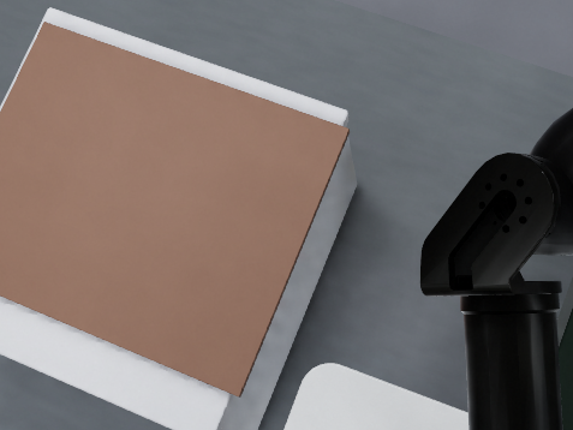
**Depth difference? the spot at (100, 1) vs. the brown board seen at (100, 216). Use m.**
It's 0.62 meters deeper.

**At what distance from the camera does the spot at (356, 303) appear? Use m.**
Depth: 1.96 meters.

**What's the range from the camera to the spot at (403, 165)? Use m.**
About 2.02 meters.

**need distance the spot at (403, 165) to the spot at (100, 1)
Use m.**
It comes to 0.81 meters.

